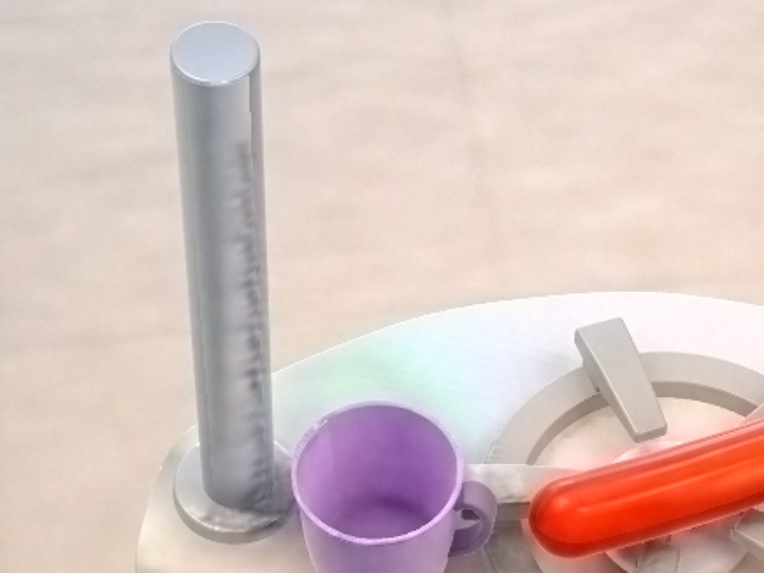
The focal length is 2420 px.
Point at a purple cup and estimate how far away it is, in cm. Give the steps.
Pixel: (366, 524)
Endpoints: (309, 551), (458, 446)
Size in the image = √((458 − 309)² + (551 − 446)²) = 182 px
True size ≈ 5.7 cm
Depth = focal length × true size / size in the image = 2420 × 5.7 / 182 = 75.8 cm
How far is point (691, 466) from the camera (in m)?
0.76
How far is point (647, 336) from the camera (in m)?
0.85
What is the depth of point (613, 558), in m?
0.79
